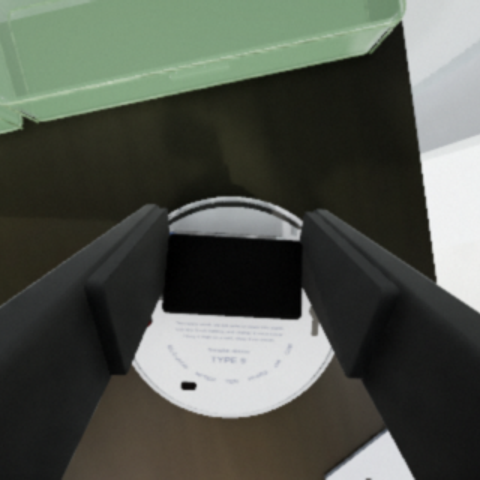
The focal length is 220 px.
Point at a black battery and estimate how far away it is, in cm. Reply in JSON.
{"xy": [257, 288], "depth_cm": 7.0}
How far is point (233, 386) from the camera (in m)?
0.10
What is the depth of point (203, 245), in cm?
7.1
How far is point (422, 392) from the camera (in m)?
0.03
